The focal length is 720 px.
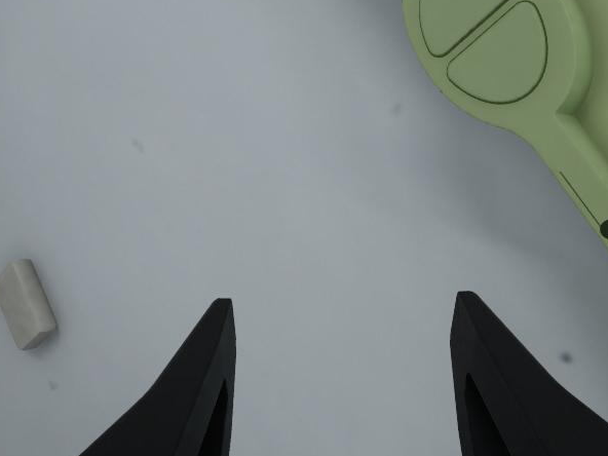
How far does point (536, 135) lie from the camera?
163 millimetres

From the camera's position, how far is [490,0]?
0.165 m

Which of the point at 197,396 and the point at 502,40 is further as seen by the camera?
the point at 502,40

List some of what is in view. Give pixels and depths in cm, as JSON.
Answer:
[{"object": "eraser", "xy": [20, 305], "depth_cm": 33.8}]

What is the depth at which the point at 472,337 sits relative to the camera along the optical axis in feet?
0.391

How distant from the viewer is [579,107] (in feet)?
0.567

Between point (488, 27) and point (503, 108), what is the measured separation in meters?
0.019

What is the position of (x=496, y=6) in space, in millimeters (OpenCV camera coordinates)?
(45, -51, 164)

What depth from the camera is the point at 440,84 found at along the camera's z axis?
0.175m

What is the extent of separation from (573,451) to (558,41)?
102mm

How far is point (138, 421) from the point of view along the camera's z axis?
9.7 centimetres

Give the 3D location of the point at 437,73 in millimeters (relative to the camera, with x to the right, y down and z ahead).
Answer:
(33, -38, 175)

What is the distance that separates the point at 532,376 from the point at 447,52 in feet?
0.311

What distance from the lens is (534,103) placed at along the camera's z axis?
16.2cm

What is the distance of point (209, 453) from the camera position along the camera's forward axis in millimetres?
125
